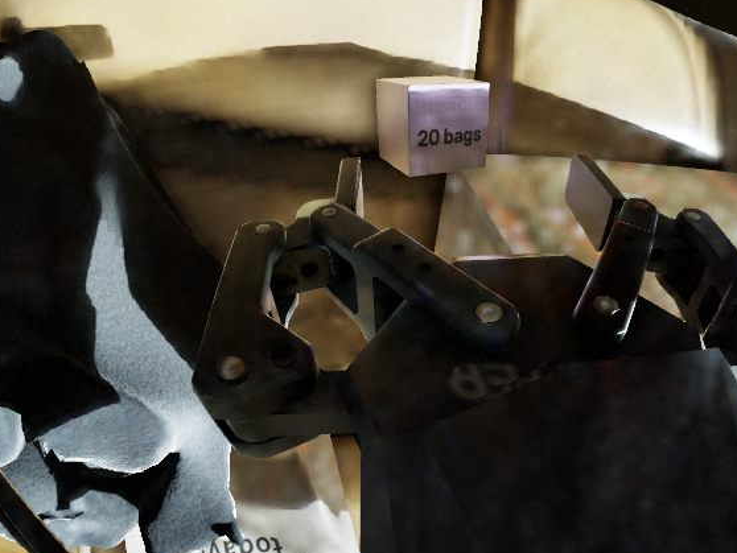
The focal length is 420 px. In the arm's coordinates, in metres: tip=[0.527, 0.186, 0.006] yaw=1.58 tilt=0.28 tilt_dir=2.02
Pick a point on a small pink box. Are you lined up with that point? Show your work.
Small pink box: at (436, 140)
Going straight down, the gripper lands at: (408, 123)
Gap right in the picture ≈ 0.017 m
Gap up in the picture ≈ -0.012 m
Picture right, in the arm's axes = (cos(yaw), sin(yaw)) = (cos(1.58), sin(1.58)) = (-0.009, 1.000)
Picture up, in the arm's axes = (-sin(yaw), cos(yaw)) = (-1.000, -0.009)
Move = gap right * picture right + gap up * picture up = 0.017 * (-0.009, 1.000) + (-0.012) * (-1.000, -0.009) = (0.012, 0.017) m
Target = tip + move = (0.527, 0.186) + (0.012, 0.017) = (0.539, 0.203) m
Length of the move = sqrt(0.012^2 + 0.017^2) = 0.021 m
Lined up (within 0.02 m)? 0.021 >= 0.02, so no
